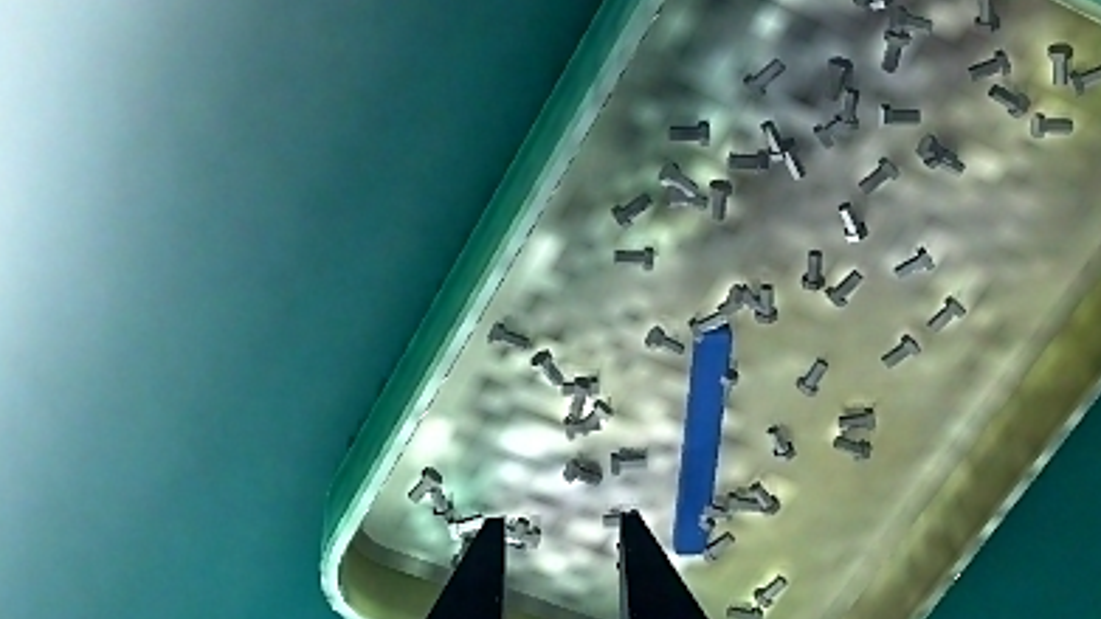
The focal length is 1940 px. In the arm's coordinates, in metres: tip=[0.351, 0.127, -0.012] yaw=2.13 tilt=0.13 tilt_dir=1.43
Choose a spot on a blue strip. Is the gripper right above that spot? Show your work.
Blue strip: pixel (685, 541)
Spot straight below the gripper: (535, 368)
Gap right in the image: about 0.015 m
Gap up in the image: about -0.023 m
Image right, in the arm's axes = (cos(yaw), sin(yaw)) = (cos(2.13), sin(2.13)) = (-0.531, 0.848)
Image up, in the arm's axes = (-sin(yaw), cos(yaw)) = (-0.848, -0.531)
Move = gap right * image right + gap up * image up = 0.015 * (-0.531, 0.848) + (-0.023) * (-0.848, -0.531) = (0.012, 0.025) m
New position = tip + move = (0.351, 0.127) + (0.012, 0.025) = (0.363, 0.152) m
Length of the move = sqrt(0.012^2 + 0.025^2) = 0.028 m
Lined up (within 0.02 m)? 0.028 >= 0.02, so no
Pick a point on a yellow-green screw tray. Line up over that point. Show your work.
Yellow-green screw tray: pixel (877, 40)
Spot straight below the gripper: (535, 368)
Gap right in the image: about 0.031 m
Gap up in the image: about 0.035 m
Image right, in the arm's axes = (cos(yaw), sin(yaw)) = (cos(2.13), sin(2.13)) = (-0.531, 0.848)
Image up, in the arm's axes = (-sin(yaw), cos(yaw)) = (-0.848, -0.531)
Move = gap right * image right + gap up * image up = 0.031 * (-0.531, 0.848) + 0.035 * (-0.848, -0.531) = (-0.046, 0.008) m
New position = tip + move = (0.351, 0.127) + (-0.046, 0.008) = (0.305, 0.135) m
Length of the move = sqrt((-0.046)^2 + 0.008^2) = 0.047 m
Lined up before the move (within 0.02 m)? 0.047 >= 0.02, so no
